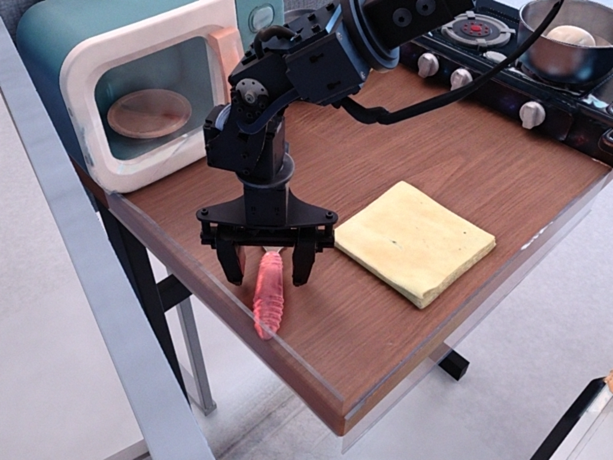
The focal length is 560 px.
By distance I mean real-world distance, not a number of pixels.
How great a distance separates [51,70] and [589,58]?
497 mm

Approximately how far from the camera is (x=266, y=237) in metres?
0.42

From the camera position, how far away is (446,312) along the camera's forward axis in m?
0.44

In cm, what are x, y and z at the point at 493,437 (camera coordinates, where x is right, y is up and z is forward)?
(37.0, -41.0, 111.6)

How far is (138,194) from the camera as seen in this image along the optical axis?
21.14 inches

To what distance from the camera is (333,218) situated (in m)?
0.41

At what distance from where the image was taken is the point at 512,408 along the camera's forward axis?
115.9 cm

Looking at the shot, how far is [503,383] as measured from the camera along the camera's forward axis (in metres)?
1.20

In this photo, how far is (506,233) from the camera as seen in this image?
506 millimetres

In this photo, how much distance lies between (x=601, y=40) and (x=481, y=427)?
78.9cm

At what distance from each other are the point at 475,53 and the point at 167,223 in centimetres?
40.3

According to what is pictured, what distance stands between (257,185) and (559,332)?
1144mm

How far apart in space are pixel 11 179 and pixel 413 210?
1.49m

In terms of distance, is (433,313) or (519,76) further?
(519,76)

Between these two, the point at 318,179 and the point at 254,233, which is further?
the point at 318,179

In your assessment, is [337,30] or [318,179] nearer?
[337,30]

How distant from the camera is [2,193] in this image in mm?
1602

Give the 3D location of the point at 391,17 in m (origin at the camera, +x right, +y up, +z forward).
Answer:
(0.041, 0.102, 0.270)

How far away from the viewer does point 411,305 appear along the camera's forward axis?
448 millimetres

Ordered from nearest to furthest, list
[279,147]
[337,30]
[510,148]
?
[337,30]
[279,147]
[510,148]

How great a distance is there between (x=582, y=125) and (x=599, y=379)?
0.28 metres

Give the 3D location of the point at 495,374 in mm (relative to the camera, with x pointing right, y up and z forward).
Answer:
(408, -311, 1214)

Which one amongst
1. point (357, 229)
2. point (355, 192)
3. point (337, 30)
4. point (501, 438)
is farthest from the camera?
point (501, 438)
